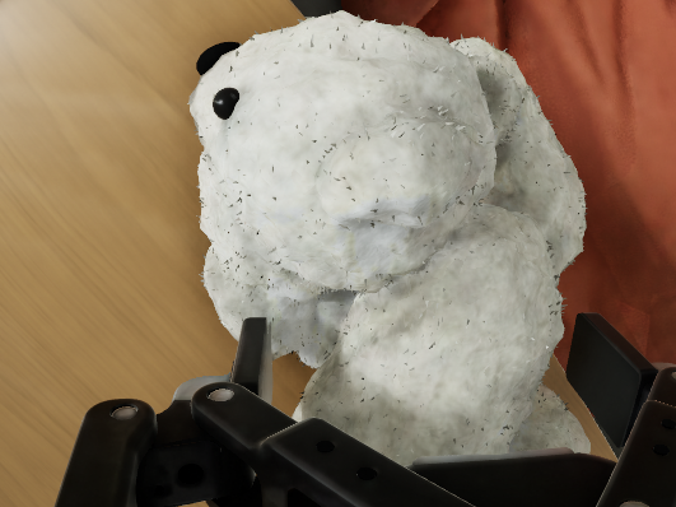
Identify whichever of the white plush dog at pixel <345, 237> and the spot at pixel <471, 484> lies farther from the camera. -> the white plush dog at pixel <345, 237>
What's the camera depth reading for the spot at pixel <405, 217>? Use inches. -> 4 inches
What is the depth value of the spot at pixel <41, 66>? Use inches. -> 6 inches
Does the camera see the spot at pixel <171, 87> from a shorter distance than the spot at pixel <584, 106>? -> yes
What's the distance to the spot at pixel <340, 443> from the camera position? Use inches. -> 3 inches
Estimate the true distance between the white plush dog at pixel <345, 237> and the spot at pixel <340, 443>. Use inches. -> 2 inches
distance from camera to the spot at pixel <23, 124>? Use inches. -> 7 inches
